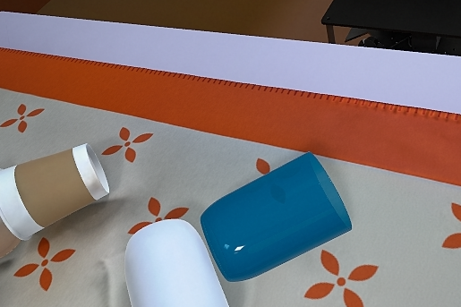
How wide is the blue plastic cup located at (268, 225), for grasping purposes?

Approx. 0.066 m

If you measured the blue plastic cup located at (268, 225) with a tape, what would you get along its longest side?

Approx. 0.102 m

